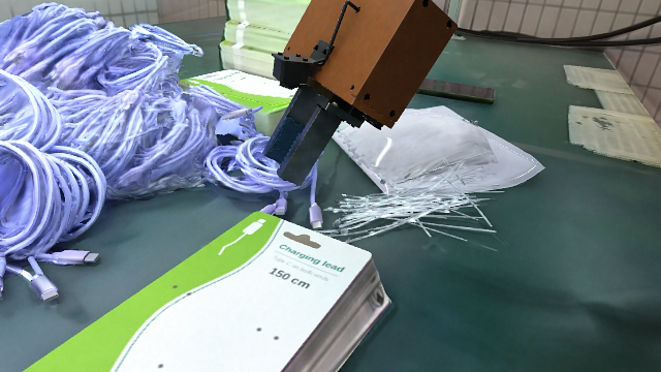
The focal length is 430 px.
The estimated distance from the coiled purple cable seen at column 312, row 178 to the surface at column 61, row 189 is 21 cm.
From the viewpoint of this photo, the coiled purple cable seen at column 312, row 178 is 42 cm away.
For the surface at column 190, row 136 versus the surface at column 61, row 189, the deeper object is the surface at column 190, row 136.
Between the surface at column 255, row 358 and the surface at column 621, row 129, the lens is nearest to the surface at column 255, row 358.
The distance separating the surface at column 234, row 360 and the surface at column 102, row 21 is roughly 53 cm.
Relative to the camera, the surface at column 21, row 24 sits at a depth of 43 cm.
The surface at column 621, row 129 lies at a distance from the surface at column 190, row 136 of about 63 cm.
